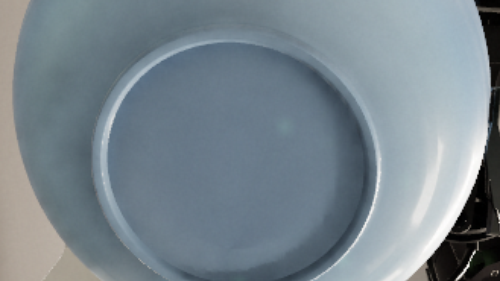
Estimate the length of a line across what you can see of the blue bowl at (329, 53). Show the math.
Physical size ≈ 11.4 cm
Edges: (12, 91), (490, 91)
Size in the image = 490 - 12 = 478 px
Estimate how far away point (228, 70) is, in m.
0.154
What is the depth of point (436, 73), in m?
0.164
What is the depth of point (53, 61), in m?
0.163
